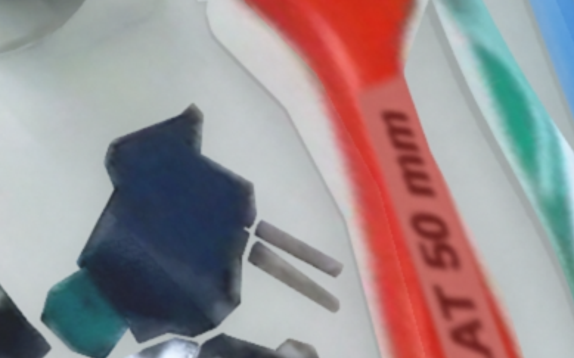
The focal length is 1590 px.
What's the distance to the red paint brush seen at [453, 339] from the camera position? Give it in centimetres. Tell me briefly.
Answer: The red paint brush seen at [453, 339] sits about 26.3 centimetres away.
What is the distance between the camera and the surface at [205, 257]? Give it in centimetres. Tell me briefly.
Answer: The depth is 26.0 centimetres.
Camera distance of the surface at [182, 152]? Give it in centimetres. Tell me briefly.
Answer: The depth is 26.9 centimetres.
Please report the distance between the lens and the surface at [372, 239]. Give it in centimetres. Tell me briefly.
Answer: 27.3 centimetres or so.
